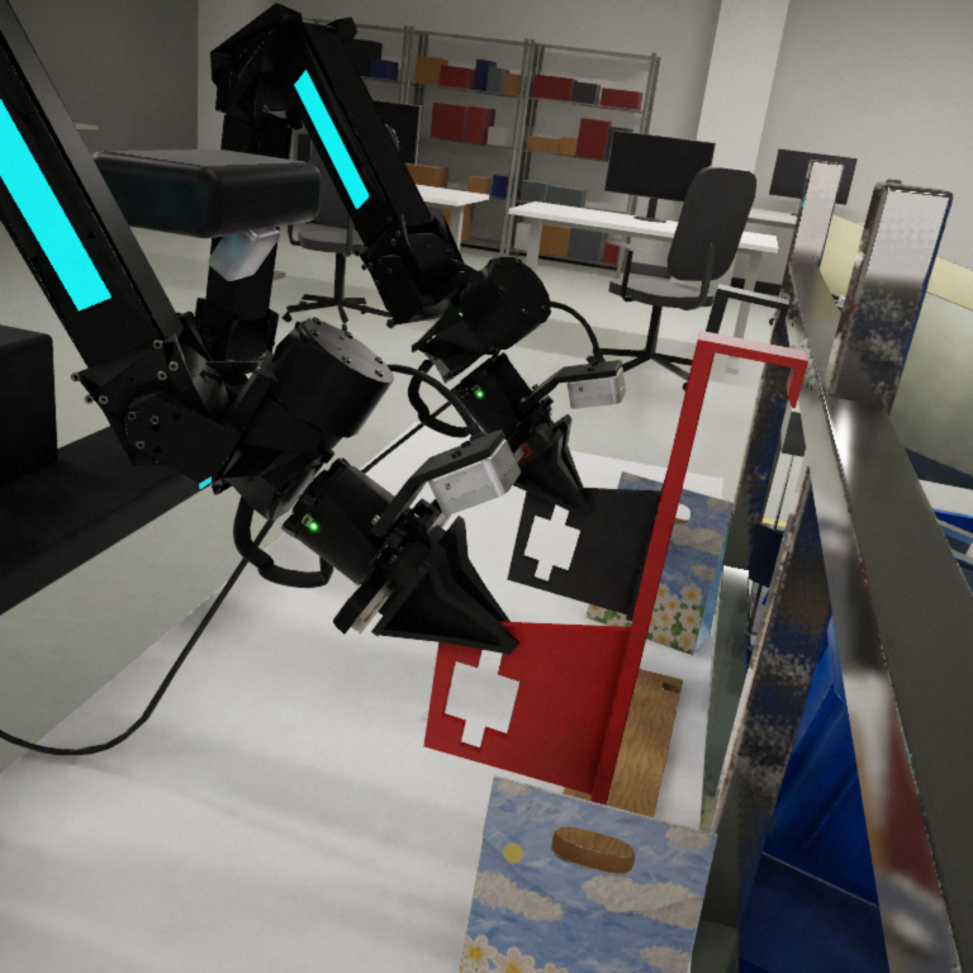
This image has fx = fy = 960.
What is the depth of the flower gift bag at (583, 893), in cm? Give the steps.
Physical size ≈ 11.8 cm
Edge pixels: (476, 873), (699, 916)
Size in pixels = √((699 − 476)² + (916 − 873)²) = 227 px
Depth = focal length × physical size ÷ size in pixels = 960 × 11.8 ÷ 227 = 49.9 cm
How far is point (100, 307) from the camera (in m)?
0.513
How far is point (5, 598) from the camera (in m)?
0.743
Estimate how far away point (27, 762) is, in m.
0.713
